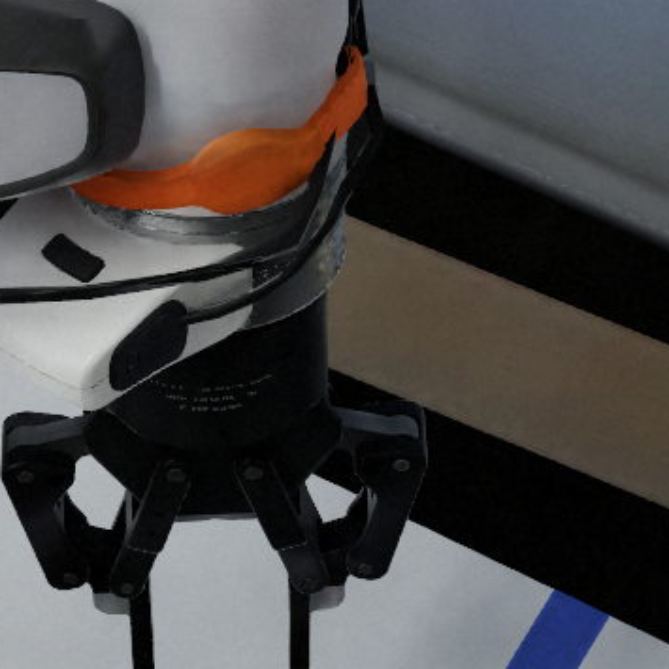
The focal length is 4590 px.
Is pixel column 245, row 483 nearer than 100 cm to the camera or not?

no

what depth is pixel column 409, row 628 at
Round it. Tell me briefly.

Depth: 174 cm.

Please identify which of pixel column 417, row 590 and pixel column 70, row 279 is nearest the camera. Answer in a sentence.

Pixel column 70, row 279 is closer.

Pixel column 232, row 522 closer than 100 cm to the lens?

no

